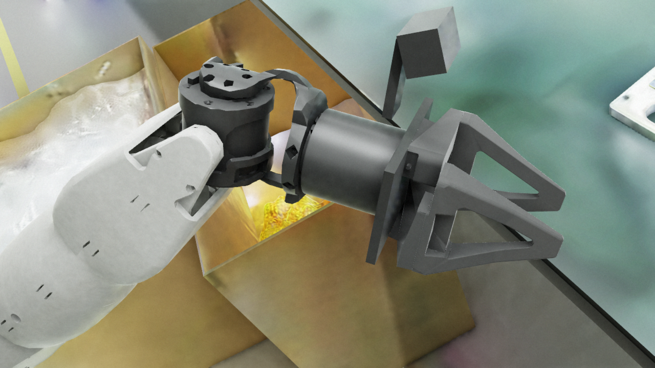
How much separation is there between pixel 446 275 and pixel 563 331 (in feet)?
0.99

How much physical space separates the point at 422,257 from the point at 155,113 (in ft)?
2.51

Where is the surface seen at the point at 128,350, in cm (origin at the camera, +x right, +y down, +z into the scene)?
(-39.3, 32.9, 124.7)

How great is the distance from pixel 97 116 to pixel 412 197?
92.7 cm

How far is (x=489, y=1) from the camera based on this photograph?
663 millimetres

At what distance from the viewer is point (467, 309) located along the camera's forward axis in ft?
3.90

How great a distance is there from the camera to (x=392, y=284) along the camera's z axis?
1024 mm

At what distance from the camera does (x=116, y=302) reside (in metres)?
0.54

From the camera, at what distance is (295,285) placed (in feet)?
3.02

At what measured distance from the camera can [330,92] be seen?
4.523ft

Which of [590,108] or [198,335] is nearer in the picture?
[590,108]

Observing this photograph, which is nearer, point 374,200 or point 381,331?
point 374,200

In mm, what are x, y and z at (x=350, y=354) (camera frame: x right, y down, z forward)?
(41, 308, 1135)

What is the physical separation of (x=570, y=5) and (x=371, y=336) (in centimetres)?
68.4

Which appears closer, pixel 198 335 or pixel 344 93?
pixel 198 335

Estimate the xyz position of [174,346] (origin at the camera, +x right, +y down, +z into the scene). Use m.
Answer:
(-0.313, 0.333, 1.292)

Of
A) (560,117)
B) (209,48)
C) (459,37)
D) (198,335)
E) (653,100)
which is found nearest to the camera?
(653,100)

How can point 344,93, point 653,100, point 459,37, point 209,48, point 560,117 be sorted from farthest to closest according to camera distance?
point 344,93 → point 209,48 → point 459,37 → point 560,117 → point 653,100

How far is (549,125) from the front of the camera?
0.55m

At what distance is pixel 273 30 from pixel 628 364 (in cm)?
89.7

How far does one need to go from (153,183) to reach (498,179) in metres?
0.29

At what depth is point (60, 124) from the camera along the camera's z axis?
1200 millimetres

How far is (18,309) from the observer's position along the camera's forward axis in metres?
0.53
